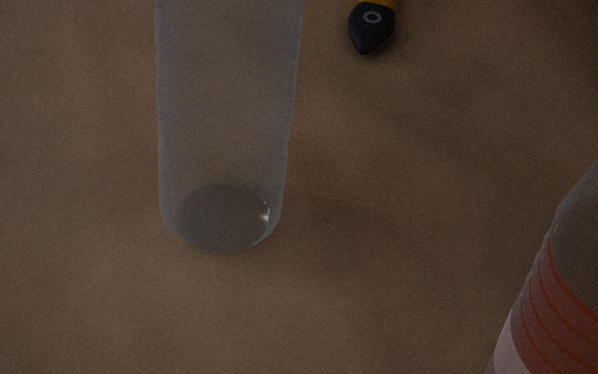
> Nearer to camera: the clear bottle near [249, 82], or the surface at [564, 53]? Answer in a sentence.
The clear bottle near [249, 82] sits closer.
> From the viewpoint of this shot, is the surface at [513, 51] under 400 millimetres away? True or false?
false
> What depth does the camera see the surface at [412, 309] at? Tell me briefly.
Somewhere near 404 millimetres.
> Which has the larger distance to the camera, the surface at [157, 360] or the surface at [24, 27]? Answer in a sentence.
The surface at [24, 27] is the more distant one.
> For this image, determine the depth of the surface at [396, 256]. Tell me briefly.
Around 423 millimetres.
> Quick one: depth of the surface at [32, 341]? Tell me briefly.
376 millimetres or so.
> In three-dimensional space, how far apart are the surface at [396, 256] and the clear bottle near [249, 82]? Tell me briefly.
Roughly 127 millimetres in a straight line.
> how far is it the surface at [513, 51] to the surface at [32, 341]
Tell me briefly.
309 millimetres
